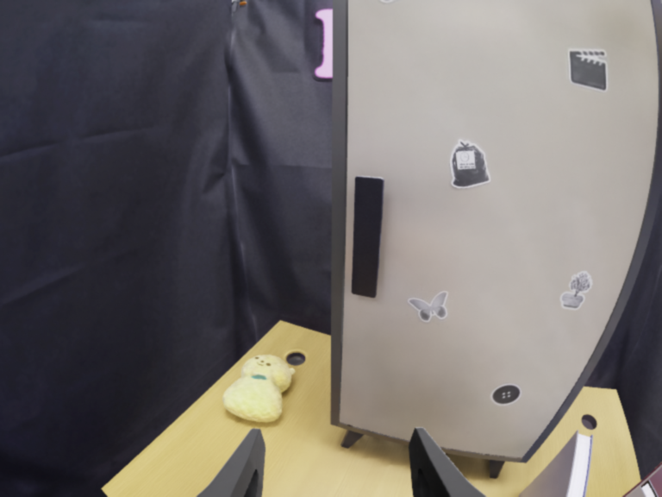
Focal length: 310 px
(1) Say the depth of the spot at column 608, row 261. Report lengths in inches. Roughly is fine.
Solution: roughly 10 in
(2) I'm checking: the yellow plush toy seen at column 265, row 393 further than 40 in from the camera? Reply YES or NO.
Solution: NO
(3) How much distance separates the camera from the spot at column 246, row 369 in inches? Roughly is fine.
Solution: roughly 27 in
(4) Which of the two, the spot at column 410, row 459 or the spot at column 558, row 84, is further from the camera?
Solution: the spot at column 558, row 84
